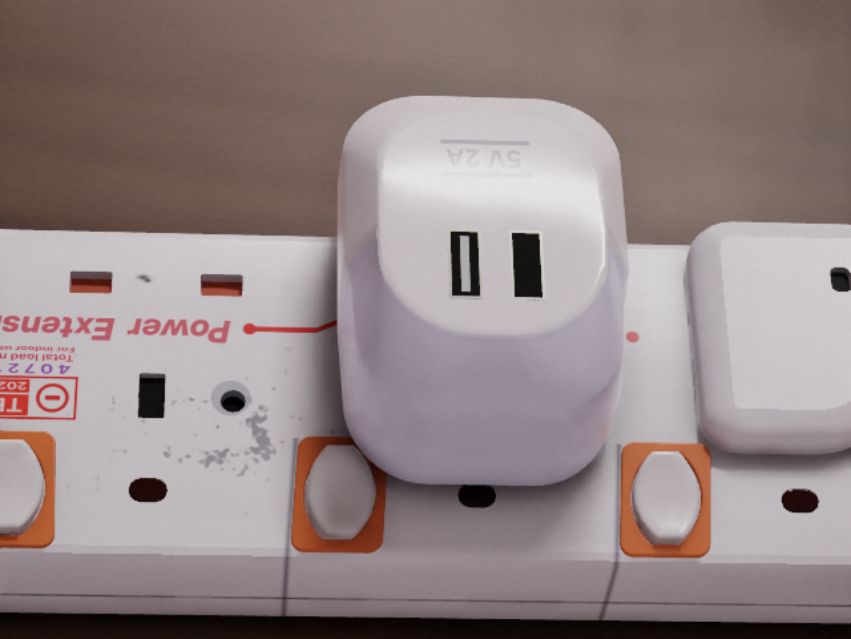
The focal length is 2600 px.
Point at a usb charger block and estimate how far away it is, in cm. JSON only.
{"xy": [486, 208], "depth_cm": 41.5}
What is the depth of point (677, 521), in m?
0.426
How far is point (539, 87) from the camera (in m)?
0.505
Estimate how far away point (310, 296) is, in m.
0.444
